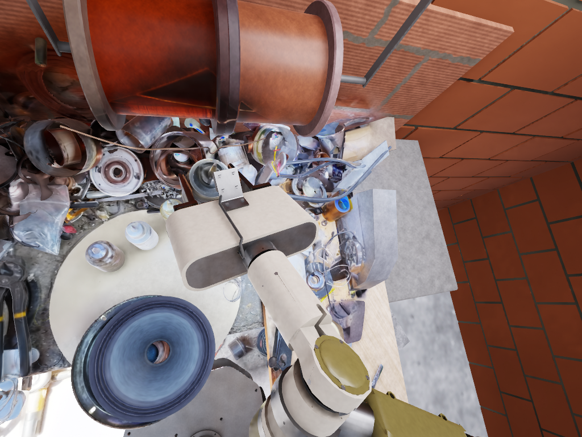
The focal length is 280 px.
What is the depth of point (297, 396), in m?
0.188
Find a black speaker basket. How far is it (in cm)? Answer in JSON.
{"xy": [83, 353], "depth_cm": 46.2}
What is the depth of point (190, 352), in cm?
51.7
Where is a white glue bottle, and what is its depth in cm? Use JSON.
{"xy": [149, 242], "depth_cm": 54.8}
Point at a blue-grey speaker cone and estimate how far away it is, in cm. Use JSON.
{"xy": [115, 372], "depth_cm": 46.8}
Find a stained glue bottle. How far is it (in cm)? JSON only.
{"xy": [115, 256], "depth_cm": 51.1}
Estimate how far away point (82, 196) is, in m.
0.595
